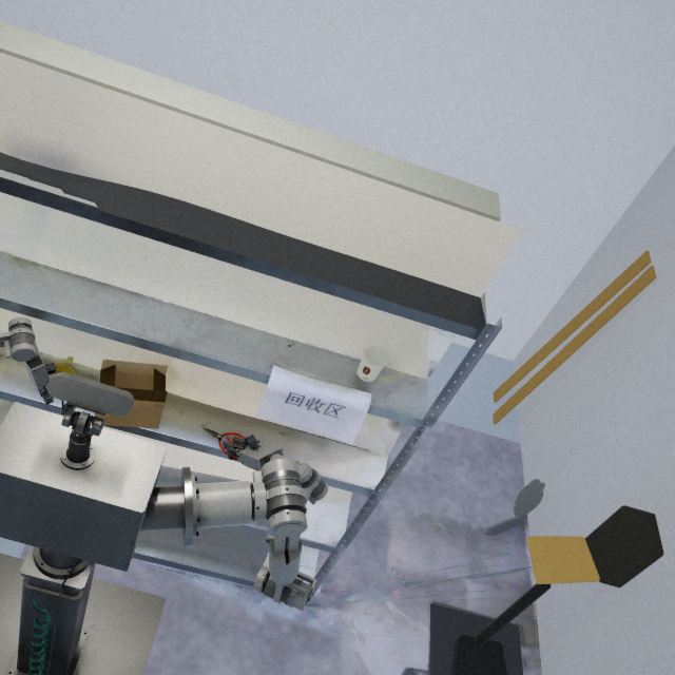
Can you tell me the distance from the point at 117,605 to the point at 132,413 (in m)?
0.634

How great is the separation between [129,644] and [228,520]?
1.012 metres

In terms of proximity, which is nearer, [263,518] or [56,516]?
[56,516]

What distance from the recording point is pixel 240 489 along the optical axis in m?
1.631

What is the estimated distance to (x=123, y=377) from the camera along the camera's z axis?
2326 mm

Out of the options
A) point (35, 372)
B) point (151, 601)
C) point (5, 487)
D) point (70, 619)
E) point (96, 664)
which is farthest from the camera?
point (151, 601)

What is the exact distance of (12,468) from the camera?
4.802 feet

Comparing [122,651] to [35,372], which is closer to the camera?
[35,372]

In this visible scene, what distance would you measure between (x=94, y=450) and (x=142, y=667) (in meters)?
1.110

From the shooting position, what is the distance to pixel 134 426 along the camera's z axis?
2.350 meters

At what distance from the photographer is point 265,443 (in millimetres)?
2266

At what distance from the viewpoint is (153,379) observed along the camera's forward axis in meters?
2.353

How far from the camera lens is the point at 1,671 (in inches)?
86.58

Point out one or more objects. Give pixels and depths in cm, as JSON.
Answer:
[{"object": "white paper cup", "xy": [367, 365], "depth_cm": 218.2}]

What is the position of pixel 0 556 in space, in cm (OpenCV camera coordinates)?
(-105.6, 68.6, 240.9)

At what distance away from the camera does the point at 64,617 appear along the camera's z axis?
190.2 centimetres

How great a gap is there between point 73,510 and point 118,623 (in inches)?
41.00

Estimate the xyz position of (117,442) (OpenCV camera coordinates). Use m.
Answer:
(-0.450, 0.215, 1.574)
